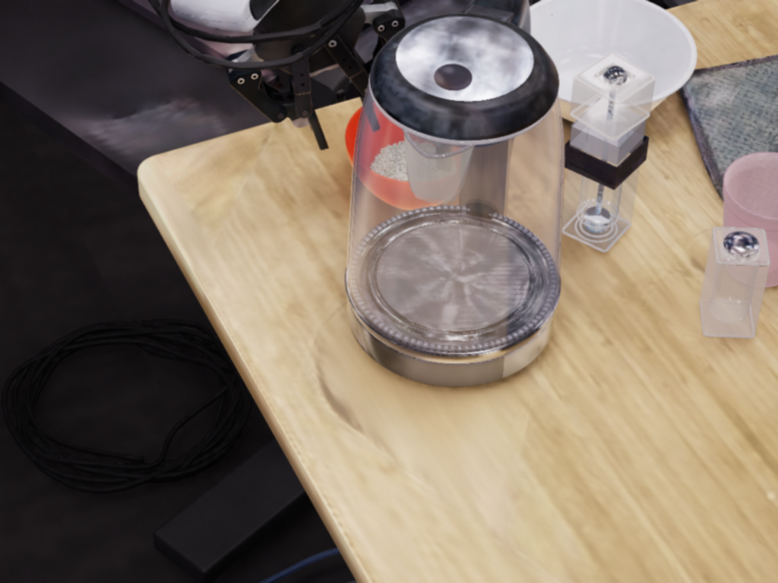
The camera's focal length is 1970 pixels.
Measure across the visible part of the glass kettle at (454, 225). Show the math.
Physical size ≈ 27.0 cm
Endpoints: (449, 386), (461, 12)
Size in the image = √((461 − 449)² + (386 − 12)²) = 374 px
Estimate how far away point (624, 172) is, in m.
1.47
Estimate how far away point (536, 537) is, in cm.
132.5
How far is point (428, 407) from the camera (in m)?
1.41
